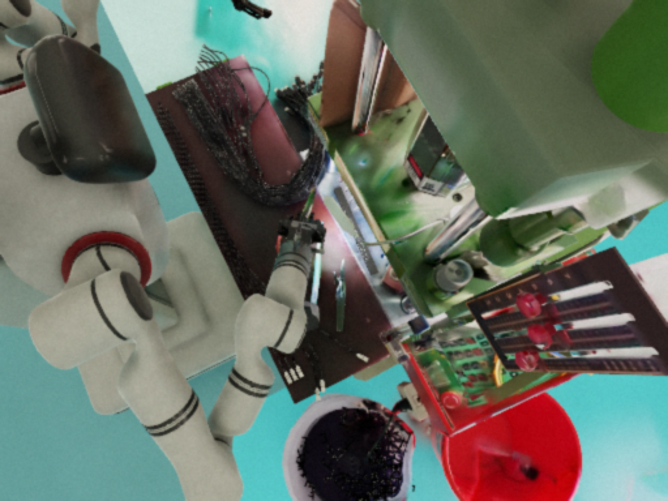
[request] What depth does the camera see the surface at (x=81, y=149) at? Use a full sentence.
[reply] The camera's distance to the surface at (x=81, y=149) comes out to 0.515m.
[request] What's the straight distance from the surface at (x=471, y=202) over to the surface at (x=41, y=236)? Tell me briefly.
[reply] The surface at (x=471, y=202) and the surface at (x=41, y=236) are 0.532m apart.
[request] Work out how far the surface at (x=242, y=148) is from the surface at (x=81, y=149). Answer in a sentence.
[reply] From the surface at (x=242, y=148) to the surface at (x=81, y=149) it is 0.582m.
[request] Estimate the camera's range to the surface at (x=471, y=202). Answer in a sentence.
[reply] The range from the camera to the surface at (x=471, y=202) is 0.562m.
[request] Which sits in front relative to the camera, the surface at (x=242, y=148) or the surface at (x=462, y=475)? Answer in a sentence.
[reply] Of the surface at (x=242, y=148) and the surface at (x=462, y=475), the lower depth value goes to the surface at (x=242, y=148).
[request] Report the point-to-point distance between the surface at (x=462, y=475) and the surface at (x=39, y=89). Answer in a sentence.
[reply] The Euclidean distance from the surface at (x=462, y=475) to the surface at (x=39, y=89) measures 1.742m.
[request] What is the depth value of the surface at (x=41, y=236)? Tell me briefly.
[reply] The surface at (x=41, y=236) is at a depth of 0.591m.
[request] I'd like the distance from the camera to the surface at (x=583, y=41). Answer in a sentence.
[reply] Seen from the camera, the surface at (x=583, y=41) lies at a depth of 0.397m.
